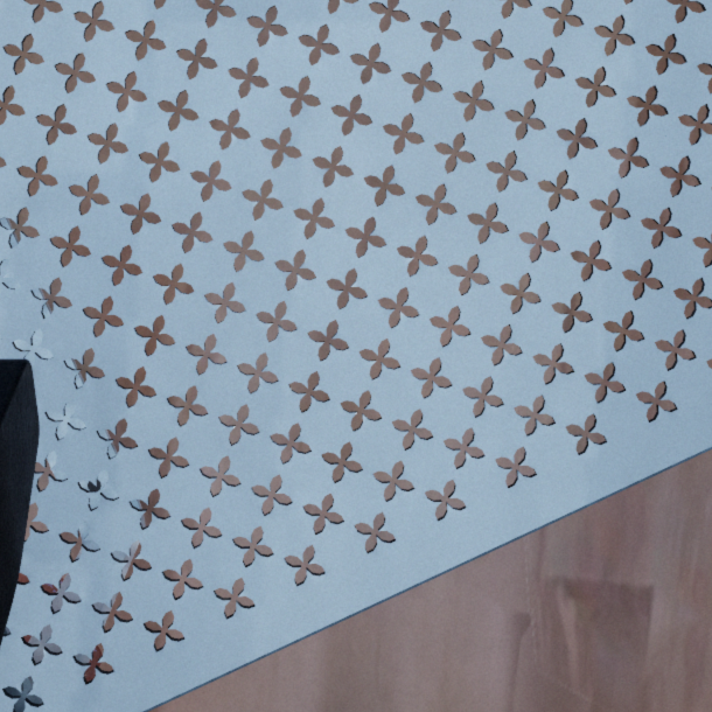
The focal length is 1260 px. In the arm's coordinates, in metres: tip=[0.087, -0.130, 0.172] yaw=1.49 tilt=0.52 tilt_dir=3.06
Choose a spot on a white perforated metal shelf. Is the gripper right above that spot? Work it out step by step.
White perforated metal shelf: at (35, 706)
Spot straight below the gripper: (324, 254)
Error right in the image ≈ -0.052 m
Error up in the image ≈ -0.066 m
Image right, in the arm's axes = (cos(yaw), sin(yaw)) = (cos(1.49), sin(1.49)) = (0.081, 0.997)
Image up, in the arm's axes = (-sin(yaw), cos(yaw)) = (-0.997, 0.081)
Move = error right * image right + error up * image up = -0.052 * (0.081, 0.997) + (-0.066) * (-0.997, 0.081) = (0.062, -0.057) m
New position = tip + move = (0.087, -0.130) + (0.062, -0.057) = (0.149, -0.187) m
Length of the move = sqrt(0.062^2 + (-0.057)^2) = 0.084 m
Lined up (within 0.02 m)? 0.084 >= 0.02, so no
